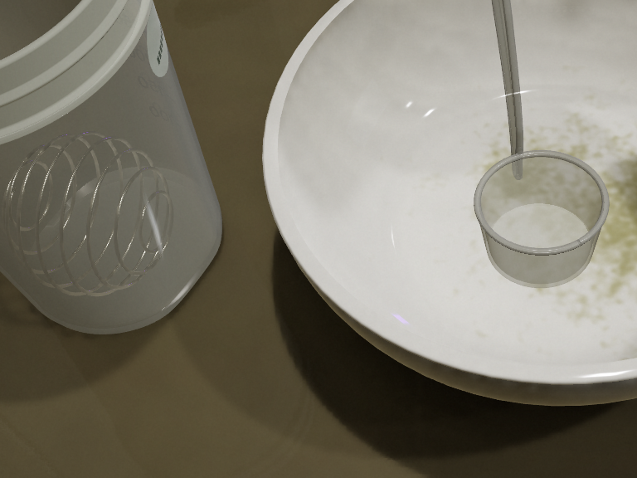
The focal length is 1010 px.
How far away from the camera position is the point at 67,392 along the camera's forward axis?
1.104ft

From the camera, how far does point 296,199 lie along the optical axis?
31.1 centimetres

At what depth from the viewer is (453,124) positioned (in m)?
0.36

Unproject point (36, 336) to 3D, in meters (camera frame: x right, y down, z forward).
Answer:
(-0.098, 0.034, 0.352)

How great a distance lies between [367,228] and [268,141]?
0.05 m

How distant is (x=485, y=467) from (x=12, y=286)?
181mm

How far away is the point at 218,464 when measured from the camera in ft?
1.02

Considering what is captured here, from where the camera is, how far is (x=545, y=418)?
301 mm

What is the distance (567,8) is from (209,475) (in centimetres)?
20.0

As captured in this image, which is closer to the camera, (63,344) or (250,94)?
(63,344)

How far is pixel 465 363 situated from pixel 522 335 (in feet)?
0.21

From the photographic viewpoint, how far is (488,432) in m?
0.30

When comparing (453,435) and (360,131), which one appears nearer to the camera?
(453,435)

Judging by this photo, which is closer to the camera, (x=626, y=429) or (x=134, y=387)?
(x=626, y=429)

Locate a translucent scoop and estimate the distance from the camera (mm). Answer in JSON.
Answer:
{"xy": [544, 217], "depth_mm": 328}

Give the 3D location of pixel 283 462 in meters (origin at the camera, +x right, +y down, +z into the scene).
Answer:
(-0.011, 0.068, 0.309)

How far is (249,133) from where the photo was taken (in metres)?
0.39

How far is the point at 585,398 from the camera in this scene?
0.827 feet
